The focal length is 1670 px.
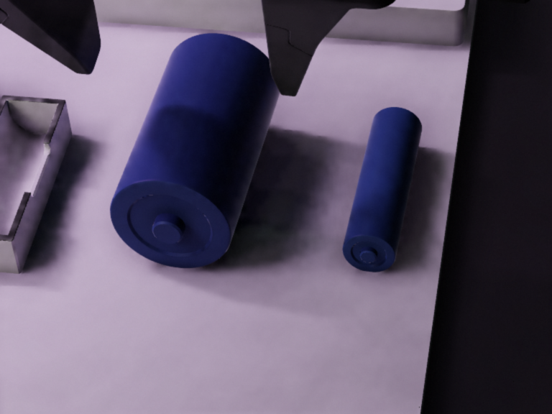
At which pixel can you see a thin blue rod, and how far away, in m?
(389,202), 0.437 m

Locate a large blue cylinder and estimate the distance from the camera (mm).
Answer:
(187,150), 427 mm

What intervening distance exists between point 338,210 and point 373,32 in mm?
72

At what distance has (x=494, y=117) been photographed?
486 mm

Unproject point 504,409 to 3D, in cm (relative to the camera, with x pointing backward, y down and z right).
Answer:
(-41.3, 5.0, 5.6)

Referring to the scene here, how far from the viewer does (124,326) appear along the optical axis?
429mm

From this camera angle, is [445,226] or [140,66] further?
[140,66]

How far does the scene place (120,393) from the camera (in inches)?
16.32

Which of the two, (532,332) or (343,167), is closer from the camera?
(532,332)

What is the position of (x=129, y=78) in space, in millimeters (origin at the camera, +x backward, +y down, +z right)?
(-497, -38, -43)

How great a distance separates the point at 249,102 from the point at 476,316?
83 mm

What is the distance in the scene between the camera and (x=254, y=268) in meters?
0.44

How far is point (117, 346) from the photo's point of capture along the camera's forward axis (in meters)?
0.42

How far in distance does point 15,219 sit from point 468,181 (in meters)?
0.13

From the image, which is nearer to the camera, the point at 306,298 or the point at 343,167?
the point at 306,298

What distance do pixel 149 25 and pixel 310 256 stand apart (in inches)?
4.30

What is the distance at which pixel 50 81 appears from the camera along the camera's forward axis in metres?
0.50

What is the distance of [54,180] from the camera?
0.47 meters

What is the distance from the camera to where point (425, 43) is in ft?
1.64
